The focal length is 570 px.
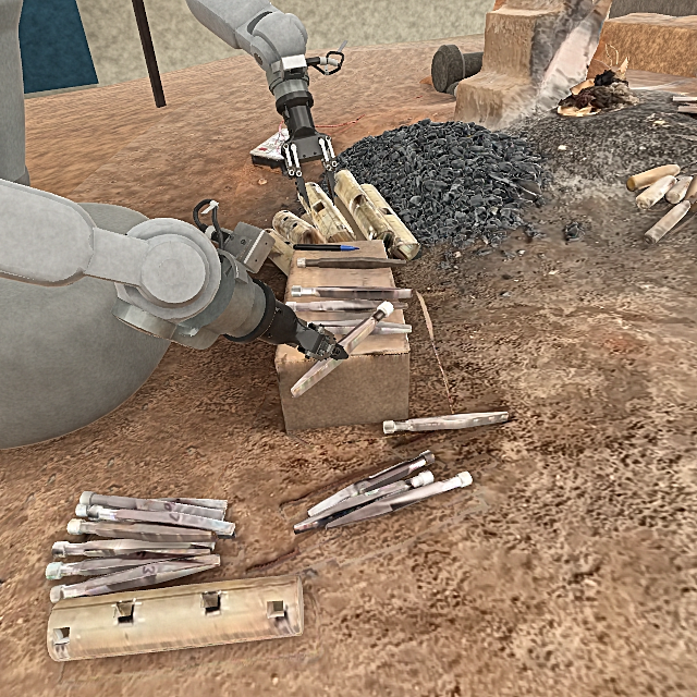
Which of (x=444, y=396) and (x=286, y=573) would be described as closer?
(x=286, y=573)

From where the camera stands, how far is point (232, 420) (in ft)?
3.167

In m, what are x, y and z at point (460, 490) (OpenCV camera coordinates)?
(0.159, 0.203, 0.813)

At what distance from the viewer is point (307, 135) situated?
101.5cm

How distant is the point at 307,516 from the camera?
31.11 inches

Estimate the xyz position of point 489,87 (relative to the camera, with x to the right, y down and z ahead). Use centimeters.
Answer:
(43.4, -80.3, 175.5)

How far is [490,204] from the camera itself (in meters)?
1.430

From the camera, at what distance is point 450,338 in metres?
1.135

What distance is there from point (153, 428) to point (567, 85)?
63.73 inches

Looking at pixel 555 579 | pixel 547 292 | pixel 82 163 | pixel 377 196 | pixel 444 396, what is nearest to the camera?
pixel 555 579

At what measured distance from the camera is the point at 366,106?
228.7cm

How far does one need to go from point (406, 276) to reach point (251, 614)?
882mm

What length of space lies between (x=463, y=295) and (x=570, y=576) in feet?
2.270

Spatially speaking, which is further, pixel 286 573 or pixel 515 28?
pixel 515 28

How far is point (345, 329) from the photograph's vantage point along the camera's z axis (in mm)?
892

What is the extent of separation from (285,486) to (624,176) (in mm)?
1218

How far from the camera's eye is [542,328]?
1.117 meters
